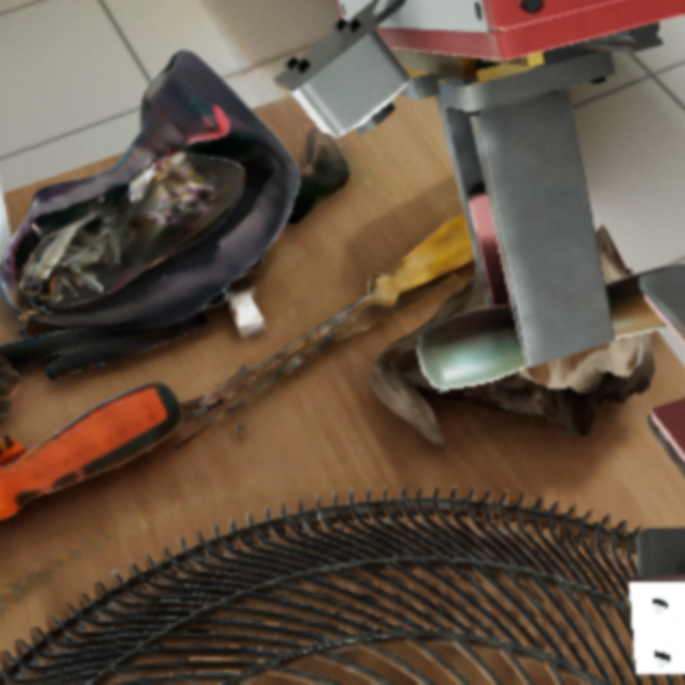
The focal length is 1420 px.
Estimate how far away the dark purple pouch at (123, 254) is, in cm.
96.3
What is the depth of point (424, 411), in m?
0.82
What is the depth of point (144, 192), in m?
0.95
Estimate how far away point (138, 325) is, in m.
0.88
